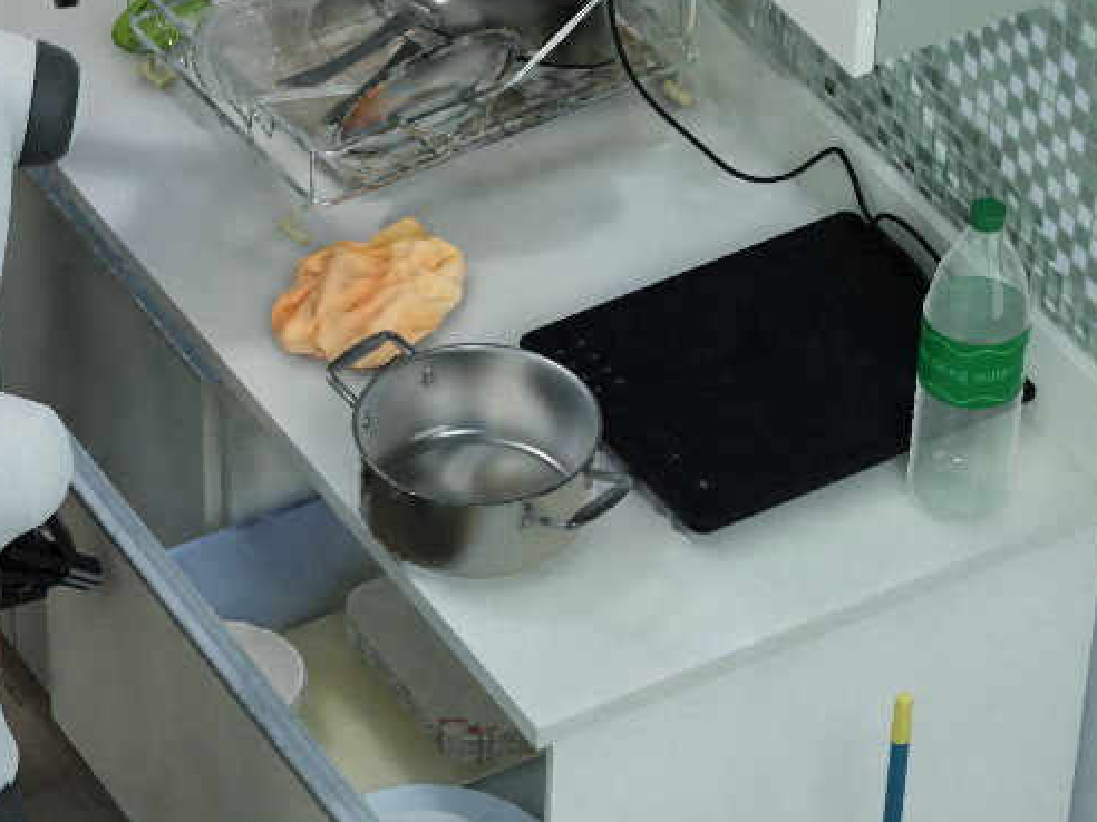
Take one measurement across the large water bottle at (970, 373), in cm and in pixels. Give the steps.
Real size ≈ 9.2 cm
Edge pixels: (916, 368), (1025, 380)
Apparent size = √((1025 - 916)² + (380 - 368)²) = 110 px
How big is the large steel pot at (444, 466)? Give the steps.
Real size ≈ 21.7 cm
Edge pixels: (357, 476), (601, 415)
Apparent size = √((601 - 357)² + (476 - 415)²) = 252 px
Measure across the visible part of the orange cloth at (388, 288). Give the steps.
Real size ≈ 18.4 cm
Edge pixels: (274, 329), (463, 262)
Apparent size = √((463 - 274)² + (329 - 262)²) = 201 px
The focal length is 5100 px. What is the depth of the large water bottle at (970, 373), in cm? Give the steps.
Distance from the camera = focal length · real size / apparent size = 5100 · 9.2 / 110 = 426.5 cm
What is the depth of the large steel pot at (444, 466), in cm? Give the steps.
Distance from the camera = focal length · real size / apparent size = 5100 · 21.7 / 252 = 439.2 cm
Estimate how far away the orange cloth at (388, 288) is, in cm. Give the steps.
Distance from the camera = focal length · real size / apparent size = 5100 · 18.4 / 201 = 466.9 cm
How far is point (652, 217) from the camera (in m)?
4.71
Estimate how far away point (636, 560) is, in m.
4.36
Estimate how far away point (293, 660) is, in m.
4.74
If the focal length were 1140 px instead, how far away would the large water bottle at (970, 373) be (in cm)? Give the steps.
Distance from the camera = focal length · real size / apparent size = 1140 · 9.2 / 110 = 95.3 cm
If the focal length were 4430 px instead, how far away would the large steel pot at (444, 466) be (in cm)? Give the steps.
Distance from the camera = focal length · real size / apparent size = 4430 · 21.7 / 252 = 381.5 cm
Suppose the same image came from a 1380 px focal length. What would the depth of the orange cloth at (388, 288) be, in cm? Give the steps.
Distance from the camera = focal length · real size / apparent size = 1380 · 18.4 / 201 = 126.3 cm
